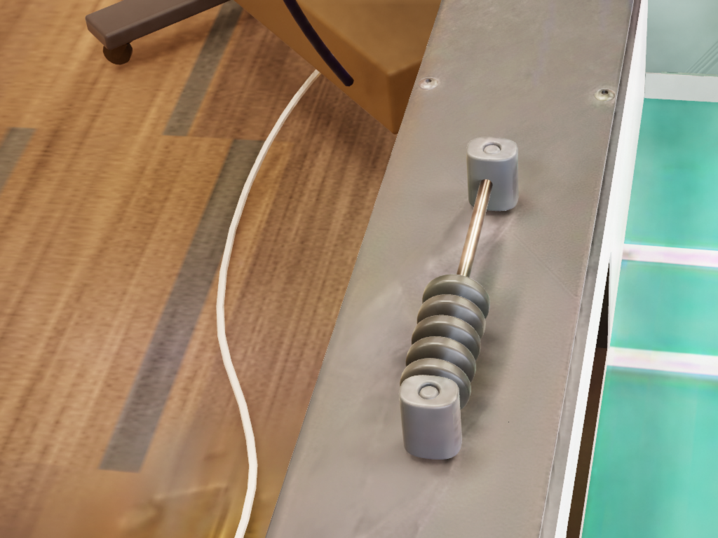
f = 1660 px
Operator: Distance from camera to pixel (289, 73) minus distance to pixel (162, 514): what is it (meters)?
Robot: 0.61 metres
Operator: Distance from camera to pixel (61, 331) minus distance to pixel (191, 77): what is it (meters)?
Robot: -0.39 metres
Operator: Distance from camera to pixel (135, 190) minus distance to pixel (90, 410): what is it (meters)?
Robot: 0.31 metres
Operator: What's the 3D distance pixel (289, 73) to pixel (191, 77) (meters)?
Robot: 0.15 metres
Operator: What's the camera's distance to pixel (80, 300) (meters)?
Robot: 2.11 metres
